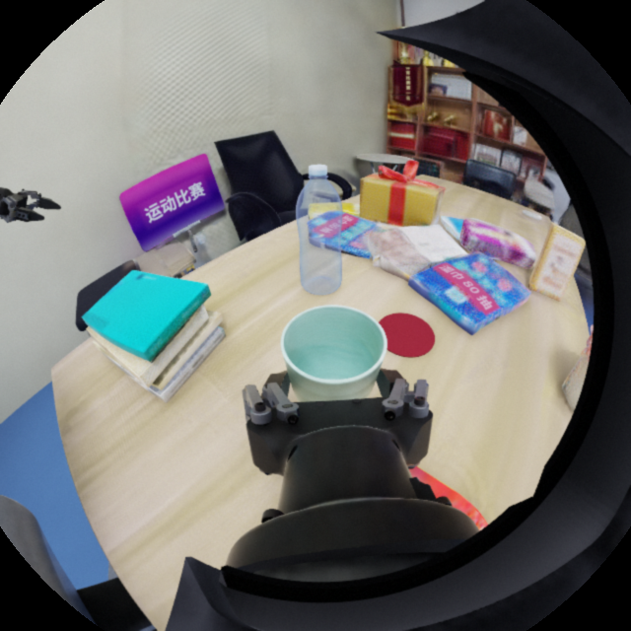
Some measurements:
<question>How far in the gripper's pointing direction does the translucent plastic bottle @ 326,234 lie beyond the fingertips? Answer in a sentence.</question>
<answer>The forward offset of the translucent plastic bottle @ 326,234 from the gripper's fingertips along the approach axis is 15.9 cm.</answer>
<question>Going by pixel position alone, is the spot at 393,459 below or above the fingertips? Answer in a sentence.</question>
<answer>The spot at 393,459 appears below the fingertips in the picture.</answer>
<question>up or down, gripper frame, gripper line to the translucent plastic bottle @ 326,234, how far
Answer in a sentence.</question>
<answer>The vertical component of the translucent plastic bottle @ 326,234's offset from the gripper axis, in the wrist image, is 15.3 cm up.</answer>
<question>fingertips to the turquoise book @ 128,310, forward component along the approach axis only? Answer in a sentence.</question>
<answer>The approach depth from the fingertips to the turquoise book @ 128,310 is about 6.8 cm.</answer>
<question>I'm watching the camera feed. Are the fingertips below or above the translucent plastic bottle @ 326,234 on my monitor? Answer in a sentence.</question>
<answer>The fingertips appear below the translucent plastic bottle @ 326,234 in the image.</answer>
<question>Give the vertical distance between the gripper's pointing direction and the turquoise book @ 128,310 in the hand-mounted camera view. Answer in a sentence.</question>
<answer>The gripper-frame vertical offset from the gripper line to the turquoise book @ 128,310 comes out to 4.9 cm up.</answer>
